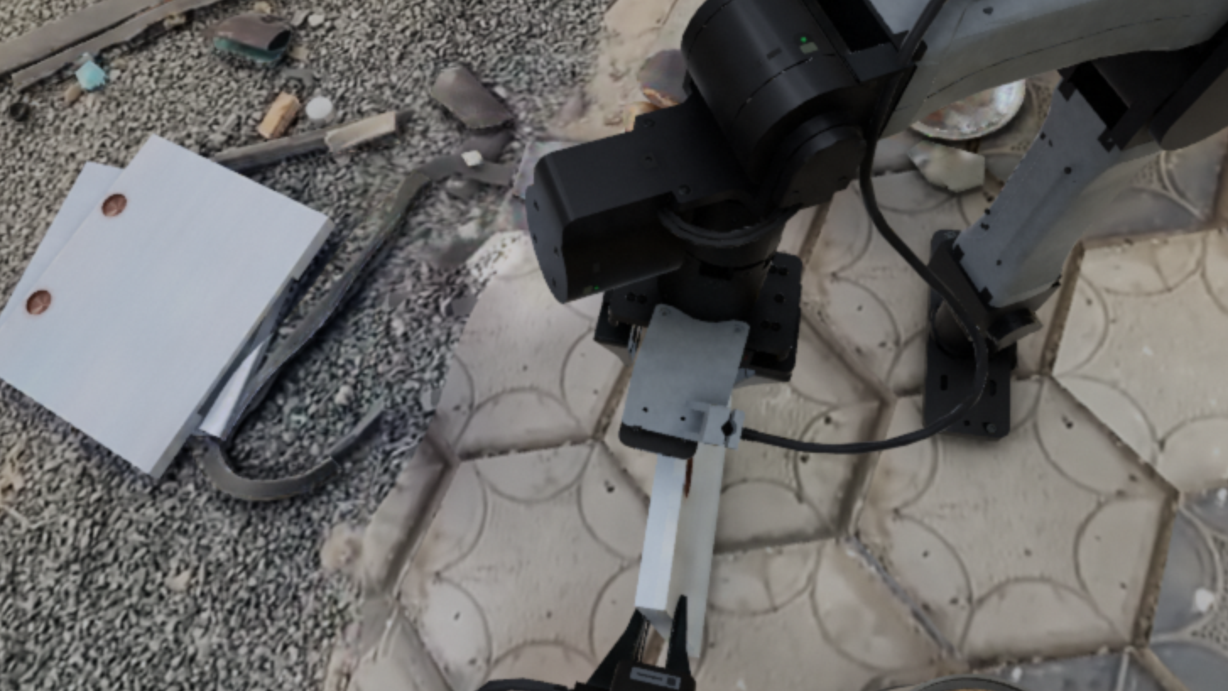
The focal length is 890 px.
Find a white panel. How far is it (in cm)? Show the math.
Pixel: (168, 228)
Opposite edges: (66, 420), (238, 174)
Span in pixels = √((238 − 66)² + (420 − 174)²) = 300 px
True span ≈ 30.2 cm
Distance = focal length × true span ÷ span in pixels = 890 × 30.2 ÷ 300 = 89.6 cm
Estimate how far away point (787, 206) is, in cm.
37.0
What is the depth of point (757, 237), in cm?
37.5
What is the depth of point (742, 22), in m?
0.35
